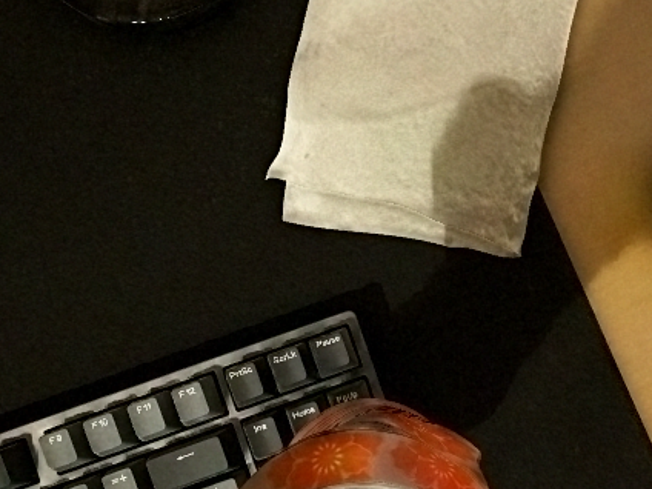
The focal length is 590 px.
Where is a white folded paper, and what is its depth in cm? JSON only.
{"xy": [388, 65], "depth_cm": 29.4}
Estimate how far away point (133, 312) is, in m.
0.29
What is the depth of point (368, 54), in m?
0.29
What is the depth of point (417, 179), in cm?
28.7
